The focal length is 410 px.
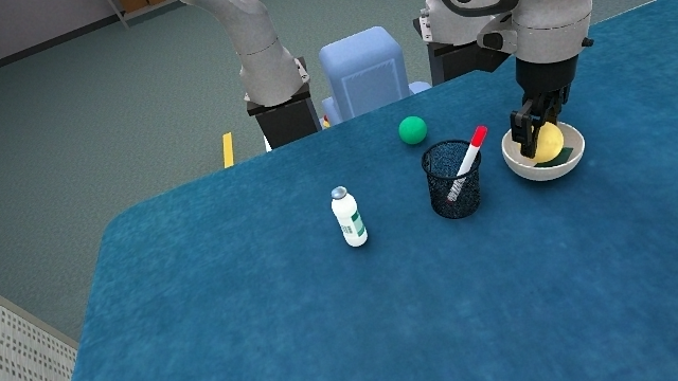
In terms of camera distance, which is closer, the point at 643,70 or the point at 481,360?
the point at 481,360

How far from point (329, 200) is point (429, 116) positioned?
289mm

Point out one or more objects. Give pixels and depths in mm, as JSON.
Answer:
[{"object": "yellow ball", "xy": [553, 144], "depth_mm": 621}, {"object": "black pen cup", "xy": [464, 209], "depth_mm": 656}, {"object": "green ball", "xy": [414, 130], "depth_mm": 790}]

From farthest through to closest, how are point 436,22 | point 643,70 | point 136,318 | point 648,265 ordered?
point 436,22
point 643,70
point 136,318
point 648,265

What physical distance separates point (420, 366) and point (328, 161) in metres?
0.460

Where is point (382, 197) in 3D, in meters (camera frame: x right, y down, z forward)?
(0.080, 0.013, 0.751)

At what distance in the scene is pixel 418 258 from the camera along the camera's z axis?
0.640m

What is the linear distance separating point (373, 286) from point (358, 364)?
0.391 ft

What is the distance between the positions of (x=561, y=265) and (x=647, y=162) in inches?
9.59

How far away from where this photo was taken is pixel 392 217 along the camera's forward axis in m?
0.712

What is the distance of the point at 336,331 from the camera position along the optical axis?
0.593m

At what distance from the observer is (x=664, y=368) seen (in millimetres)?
456

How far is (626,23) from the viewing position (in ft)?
2.998

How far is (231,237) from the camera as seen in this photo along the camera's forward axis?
78.6cm

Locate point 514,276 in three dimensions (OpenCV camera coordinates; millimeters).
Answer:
(246, 121, 577)

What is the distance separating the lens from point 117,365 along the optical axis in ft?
2.149

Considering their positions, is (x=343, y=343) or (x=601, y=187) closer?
(x=343, y=343)

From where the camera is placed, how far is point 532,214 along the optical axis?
640 mm
